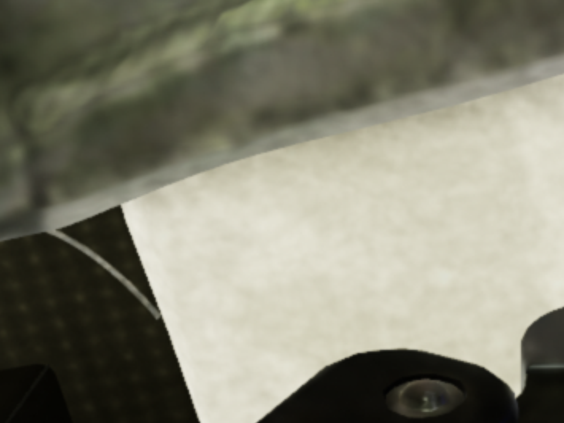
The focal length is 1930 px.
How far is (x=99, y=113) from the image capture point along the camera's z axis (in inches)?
12.64

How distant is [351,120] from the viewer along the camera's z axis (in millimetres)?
314

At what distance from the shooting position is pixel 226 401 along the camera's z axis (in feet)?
1.135

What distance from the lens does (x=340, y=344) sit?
336mm

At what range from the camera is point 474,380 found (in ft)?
0.396

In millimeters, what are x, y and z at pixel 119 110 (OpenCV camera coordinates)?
(-26, -17, 321)

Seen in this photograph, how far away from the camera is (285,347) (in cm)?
33.8

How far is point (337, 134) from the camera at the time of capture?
322mm

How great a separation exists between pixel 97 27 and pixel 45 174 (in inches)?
1.06

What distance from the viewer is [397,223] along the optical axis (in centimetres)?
32.6

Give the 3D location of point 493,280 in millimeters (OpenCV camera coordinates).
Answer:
(36, 12, 327)

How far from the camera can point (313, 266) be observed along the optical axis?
13.06 inches

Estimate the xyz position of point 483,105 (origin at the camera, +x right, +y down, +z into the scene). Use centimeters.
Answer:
(3.3, -1.7, 31.6)
